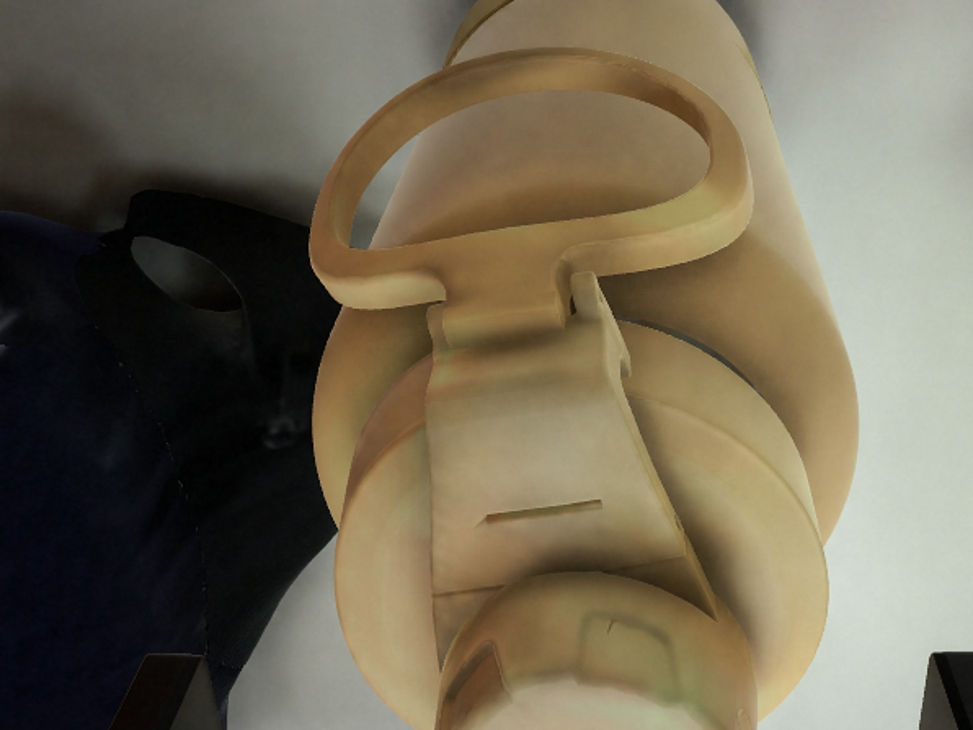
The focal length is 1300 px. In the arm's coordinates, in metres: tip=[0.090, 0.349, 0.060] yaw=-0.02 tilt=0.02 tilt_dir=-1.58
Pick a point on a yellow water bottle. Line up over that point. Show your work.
Yellow water bottle: pixel (632, 417)
Going straight down, the gripper lands at: (575, 629)
Offset right in the image ≈ 0.007 m
Offset up in the image ≈ 0.030 m
Image right, in the arm's axes = (cos(yaw), sin(yaw)) = (cos(-0.02), sin(-0.02)) = (1.000, -0.020)
Image up, in the arm's axes = (-sin(yaw), cos(yaw)) = (0.020, 1.000)
Move = offset right · image right + offset up · image up = 0.007 · (1.000, -0.020) + 0.030 · (0.020, 1.000) = (0.008, 0.030) m
Goal = tip + move = (0.090, 0.349) + (0.008, 0.030) = (0.098, 0.379) m
Length of the move = √(0.008² + 0.030²) = 0.031 m
Lined up before moving (within 0.02 m)? 0.031 ≥ 0.02, so no
